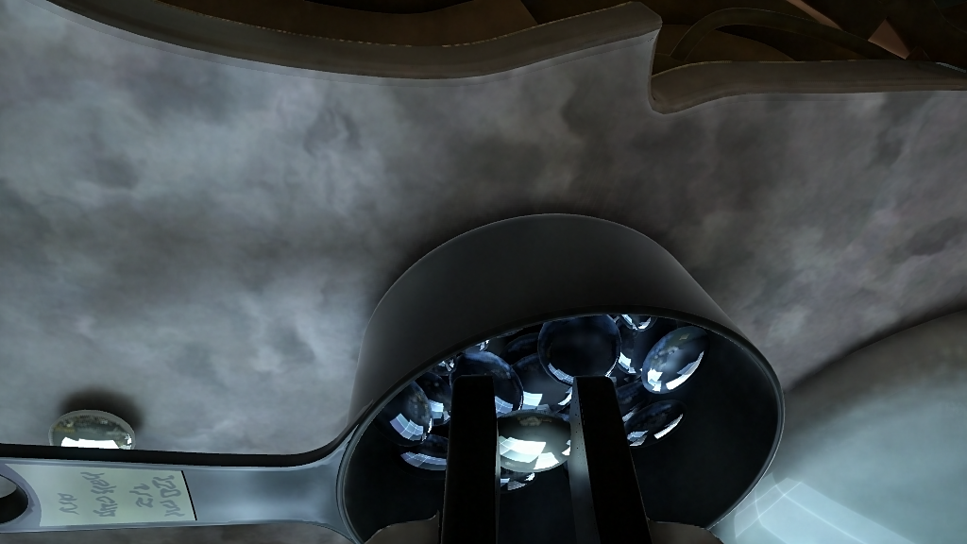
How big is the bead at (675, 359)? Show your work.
Actual size: about 1.7 cm
Edges: (646, 389), (704, 331)
Size in pixels = sqrt((704 - 646)^2 + (389 - 331)^2) = 82 px
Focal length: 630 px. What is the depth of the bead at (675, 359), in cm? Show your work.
Distance = focal length * actual size / size in pixels = 630 * 1.7 / 82 = 13.1 cm
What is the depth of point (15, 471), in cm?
10.5
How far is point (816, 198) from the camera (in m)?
0.138
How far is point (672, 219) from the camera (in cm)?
13.6
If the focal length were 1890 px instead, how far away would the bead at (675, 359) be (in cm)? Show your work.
Distance = focal length * actual size / size in pixels = 1890 * 1.7 / 82 = 39.2 cm
